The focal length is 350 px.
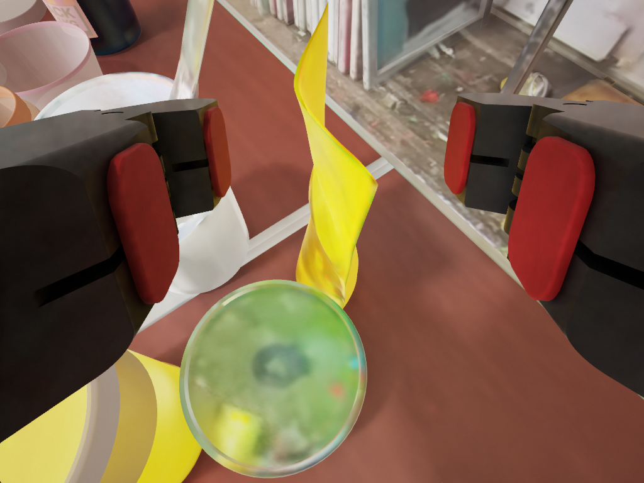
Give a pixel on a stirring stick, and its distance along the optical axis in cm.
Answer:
[194,21], 17.0 cm

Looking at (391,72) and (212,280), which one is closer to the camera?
(212,280)

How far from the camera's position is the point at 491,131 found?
12.2 centimetres

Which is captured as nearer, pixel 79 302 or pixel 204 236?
pixel 79 302

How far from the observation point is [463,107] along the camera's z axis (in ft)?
0.437

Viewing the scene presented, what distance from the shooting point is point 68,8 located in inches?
16.02

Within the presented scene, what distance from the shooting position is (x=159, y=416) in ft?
0.614

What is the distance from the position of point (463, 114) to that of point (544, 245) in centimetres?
7.5

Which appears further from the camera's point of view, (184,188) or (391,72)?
(391,72)

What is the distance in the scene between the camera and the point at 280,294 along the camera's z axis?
25.2cm

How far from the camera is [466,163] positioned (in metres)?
0.132

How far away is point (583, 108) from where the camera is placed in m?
0.093

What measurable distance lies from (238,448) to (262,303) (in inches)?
3.52

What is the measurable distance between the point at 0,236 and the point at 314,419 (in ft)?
0.665

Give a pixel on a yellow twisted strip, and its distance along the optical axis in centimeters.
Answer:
(326, 247), 20.3 centimeters

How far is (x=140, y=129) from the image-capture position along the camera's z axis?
0.083m

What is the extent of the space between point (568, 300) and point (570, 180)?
24 mm

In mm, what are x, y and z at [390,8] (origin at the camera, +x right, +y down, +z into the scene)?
(218, -743, 1117)

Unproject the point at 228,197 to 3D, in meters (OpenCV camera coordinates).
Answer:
(-0.070, -0.033, 0.262)
